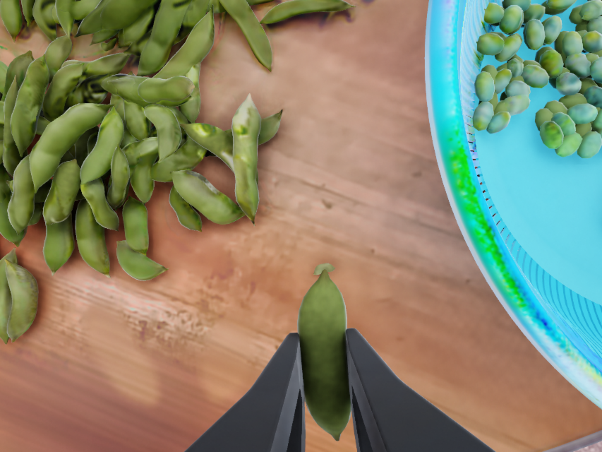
closest between the long pod at (246, 186) and the green pod at (329, 381):
the green pod
the point at (384, 373) depth from viewpoint:
0.08 m
the point at (464, 258) distance from lens:
0.21 m
depth to the small pod at (207, 134):
0.20 m
Euclidean distance the green pod at (329, 381) to the small pod at (207, 134):
0.14 m
the point at (536, 373) z-depth:
0.21 m
